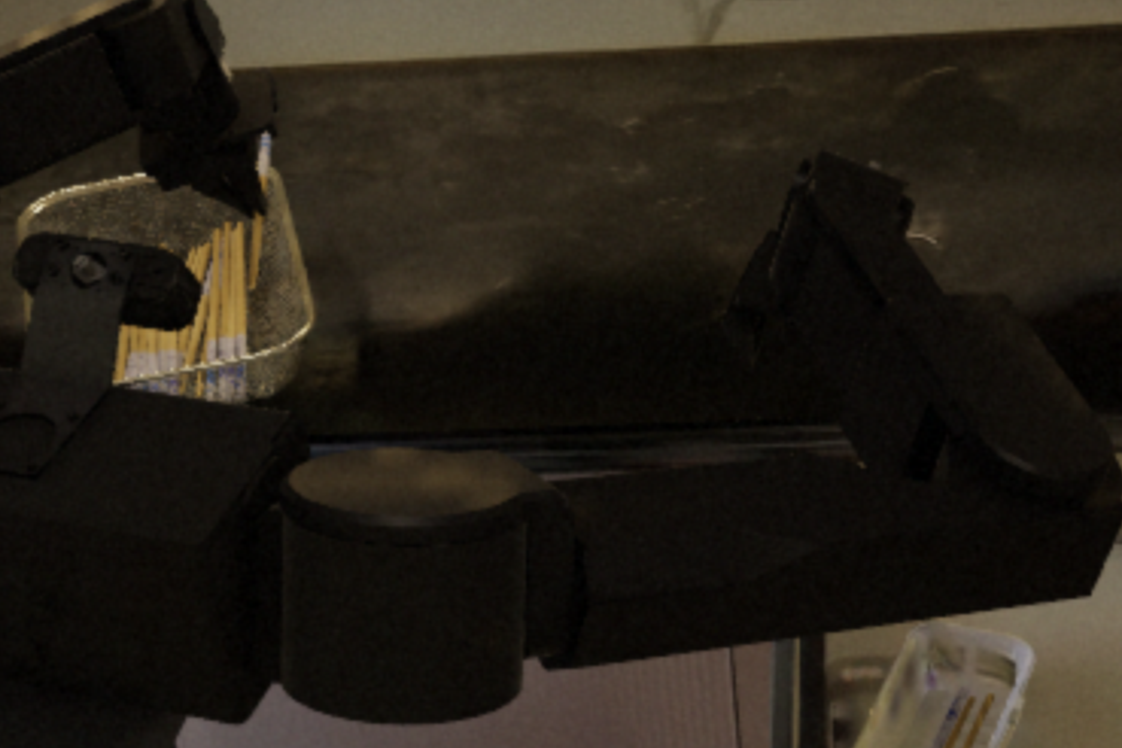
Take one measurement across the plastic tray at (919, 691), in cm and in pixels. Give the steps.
Physical size: about 10.0 cm
Opposite edges: (885, 682), (1009, 742)
Size in pixels = sqrt((1009 - 885)^2 + (742 - 682)^2) = 138 px
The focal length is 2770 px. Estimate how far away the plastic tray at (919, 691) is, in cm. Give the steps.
Distance = focal length * physical size / size in pixels = 2770 * 10.0 / 138 = 200.7 cm
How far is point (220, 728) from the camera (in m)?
2.285
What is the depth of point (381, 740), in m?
2.283
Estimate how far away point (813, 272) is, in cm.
165.8
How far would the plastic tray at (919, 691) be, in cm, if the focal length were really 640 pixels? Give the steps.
Distance = focal length * physical size / size in pixels = 640 * 10.0 / 138 = 46.4 cm
